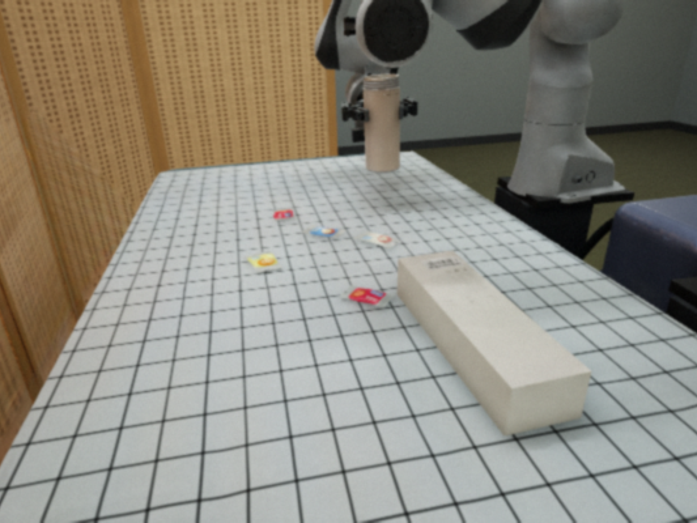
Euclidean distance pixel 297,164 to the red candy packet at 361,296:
75.0 cm.
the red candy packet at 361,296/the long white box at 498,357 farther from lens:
The red candy packet.
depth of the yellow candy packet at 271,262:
74.2 cm.
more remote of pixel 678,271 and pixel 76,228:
Pixel 76,228.
